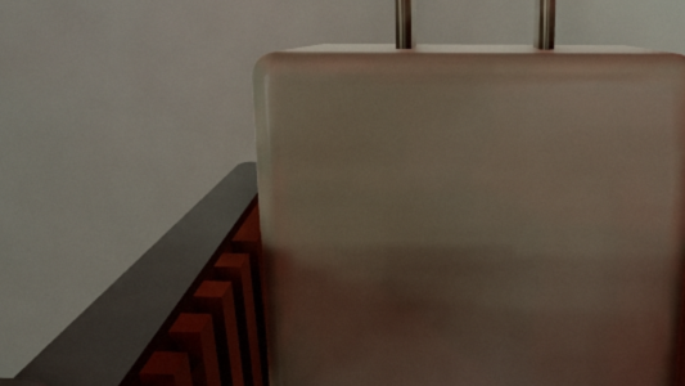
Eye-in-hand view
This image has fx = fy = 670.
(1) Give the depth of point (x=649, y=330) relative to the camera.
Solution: ~0.052 m
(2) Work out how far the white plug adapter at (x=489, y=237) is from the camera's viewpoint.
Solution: ~0.053 m
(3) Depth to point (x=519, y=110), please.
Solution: ~0.050 m
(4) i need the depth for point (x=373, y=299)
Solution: ~0.056 m
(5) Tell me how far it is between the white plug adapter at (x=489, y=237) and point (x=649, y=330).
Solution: ~0.016 m
